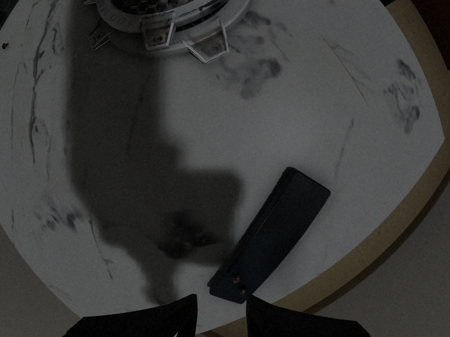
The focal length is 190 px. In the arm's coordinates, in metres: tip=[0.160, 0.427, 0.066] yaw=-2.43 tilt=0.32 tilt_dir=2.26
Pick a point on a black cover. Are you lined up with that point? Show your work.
Black cover: at (291, 222)
Spot straight below the gripper: (223, 257)
Offset right in the picture ≈ 0.045 m
Offset up in the picture ≈ 0.037 m
Picture right, in the arm's axes = (cos(yaw), sin(yaw)) = (cos(-2.43), sin(-2.43)) = (-0.757, -0.653)
Picture up, in the arm's axes = (-sin(yaw), cos(yaw)) = (0.653, -0.757)
Move = offset right * picture right + offset up * picture up = 0.045 * (-0.757, -0.653) + 0.037 * (0.653, -0.757) = (-0.010, -0.057) m
Target = tip + move = (0.160, 0.427) + (-0.010, -0.057) = (0.150, 0.370) m
Length of the move = sqrt((-0.010)^2 + (-0.057)^2) = 0.058 m
Lined up (within 0.02 m)? 0.058 >= 0.02, so no
